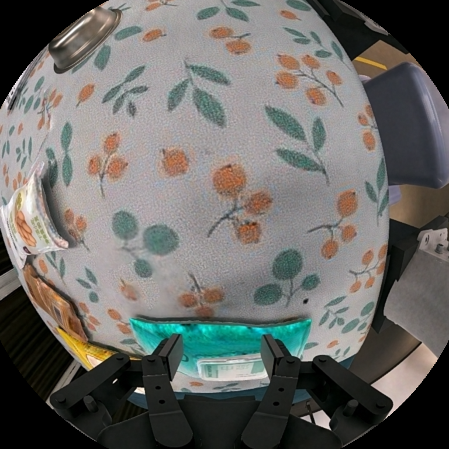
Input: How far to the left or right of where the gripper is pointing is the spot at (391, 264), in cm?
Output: The off-center distance of the spot at (391, 264) from the gripper centerline is 24.1 cm to the right.
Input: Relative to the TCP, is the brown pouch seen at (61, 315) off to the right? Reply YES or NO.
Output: NO
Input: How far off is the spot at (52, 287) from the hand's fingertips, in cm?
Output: The gap from the gripper tips to the spot at (52, 287) is around 29.6 cm.
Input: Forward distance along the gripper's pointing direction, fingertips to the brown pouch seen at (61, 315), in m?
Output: The remaining forward travel before the fingers are even with the brown pouch seen at (61, 315) is 0.047 m.
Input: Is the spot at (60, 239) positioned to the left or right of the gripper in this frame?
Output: In the photo, the spot at (60, 239) is found to the left of the gripper.
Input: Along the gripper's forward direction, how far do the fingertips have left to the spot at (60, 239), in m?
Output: The axial distance from the jaws to the spot at (60, 239) is 0.010 m.
